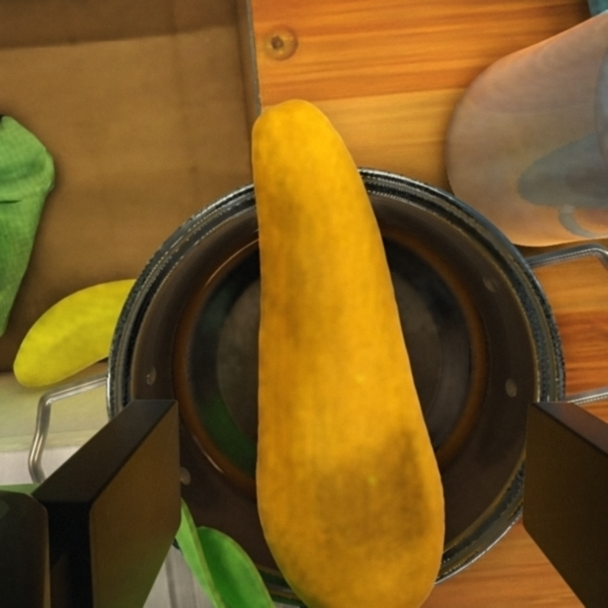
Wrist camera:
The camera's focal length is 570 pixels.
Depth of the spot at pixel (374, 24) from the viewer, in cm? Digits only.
13.9
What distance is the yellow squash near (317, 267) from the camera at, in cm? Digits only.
9.8
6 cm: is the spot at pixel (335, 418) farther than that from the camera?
yes
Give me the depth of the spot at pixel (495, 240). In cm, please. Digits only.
11.7
